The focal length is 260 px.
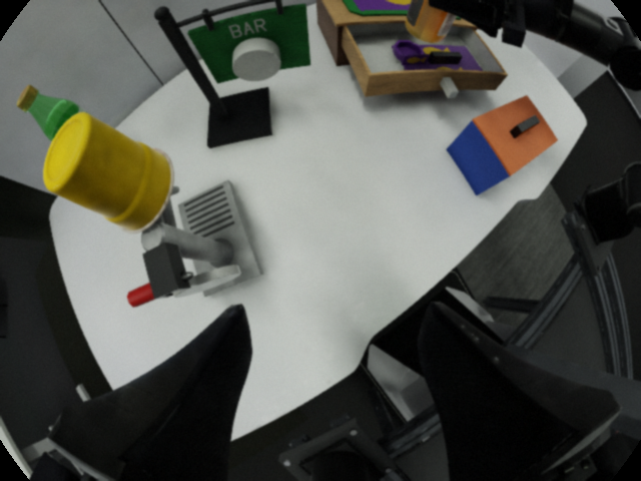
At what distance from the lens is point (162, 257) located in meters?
0.170

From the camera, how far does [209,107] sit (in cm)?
35.5

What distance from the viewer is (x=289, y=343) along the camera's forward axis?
1.040 ft

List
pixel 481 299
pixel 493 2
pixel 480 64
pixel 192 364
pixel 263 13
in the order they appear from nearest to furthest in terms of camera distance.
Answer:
1. pixel 192 364
2. pixel 493 2
3. pixel 263 13
4. pixel 480 64
5. pixel 481 299

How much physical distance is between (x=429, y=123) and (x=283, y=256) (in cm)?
29.8

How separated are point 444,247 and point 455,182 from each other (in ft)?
0.323

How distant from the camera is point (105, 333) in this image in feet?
1.056

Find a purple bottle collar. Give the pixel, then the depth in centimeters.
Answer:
(420, 51), 30.1 centimeters

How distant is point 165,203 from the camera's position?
169mm

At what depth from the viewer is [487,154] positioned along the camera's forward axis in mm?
270

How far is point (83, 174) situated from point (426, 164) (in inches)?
15.09

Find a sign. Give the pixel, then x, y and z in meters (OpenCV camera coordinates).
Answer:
(236, 118), at (-0.126, -0.184, 0.350)

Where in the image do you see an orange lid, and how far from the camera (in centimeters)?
(513, 124), 25.7 centimeters

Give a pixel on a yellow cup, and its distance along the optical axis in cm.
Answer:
(129,195), 13.8 cm

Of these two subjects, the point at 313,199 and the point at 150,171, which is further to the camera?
the point at 313,199

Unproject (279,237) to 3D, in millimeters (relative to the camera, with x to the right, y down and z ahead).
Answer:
(-53, -3, 336)

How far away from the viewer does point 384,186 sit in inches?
13.46

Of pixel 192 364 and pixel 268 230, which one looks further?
pixel 268 230

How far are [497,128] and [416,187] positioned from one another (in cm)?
14.2

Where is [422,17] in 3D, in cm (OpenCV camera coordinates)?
(10.9, -23.9, 19.1)

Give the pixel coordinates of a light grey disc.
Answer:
[261,59]

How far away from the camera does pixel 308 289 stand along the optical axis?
0.326m
